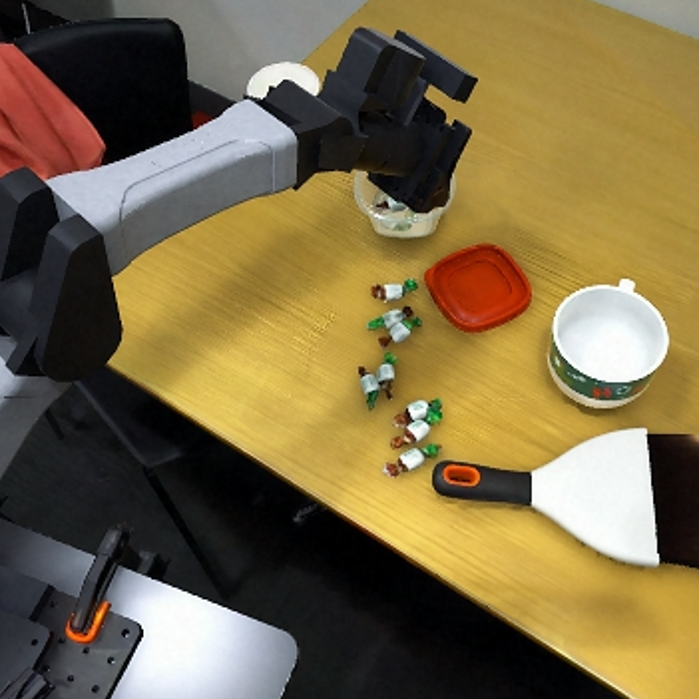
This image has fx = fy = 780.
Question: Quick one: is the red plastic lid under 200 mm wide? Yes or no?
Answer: Yes.

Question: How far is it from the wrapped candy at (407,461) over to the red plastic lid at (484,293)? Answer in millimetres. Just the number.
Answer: 240

